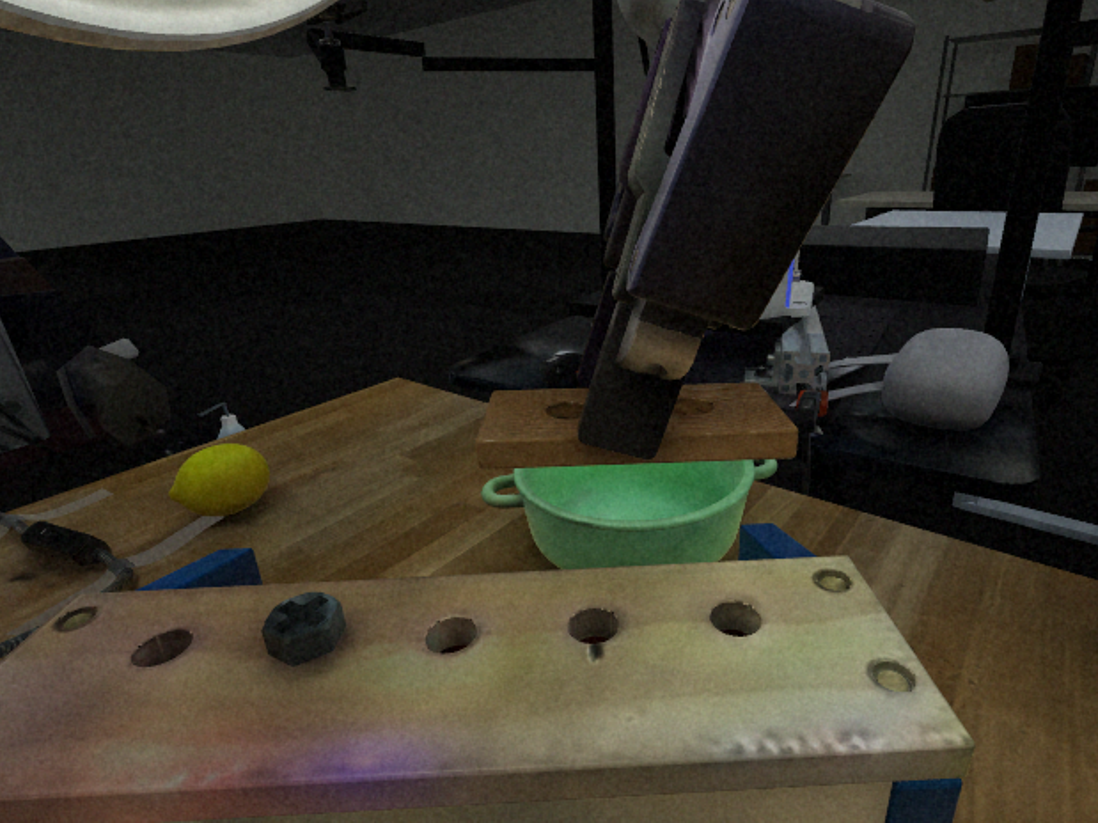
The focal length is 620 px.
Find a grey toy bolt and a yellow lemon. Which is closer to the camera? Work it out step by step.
Grey toy bolt: pixel (316, 619), depth ≈ 17.2 cm
Yellow lemon: pixel (208, 474), depth ≈ 44.2 cm
Comparison: 17.2 < 44.2
Answer: grey toy bolt
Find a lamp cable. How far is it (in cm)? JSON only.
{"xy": [68, 550], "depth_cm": 40.8}
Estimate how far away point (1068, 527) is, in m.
1.643
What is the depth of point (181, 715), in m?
0.152
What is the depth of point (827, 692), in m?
0.151
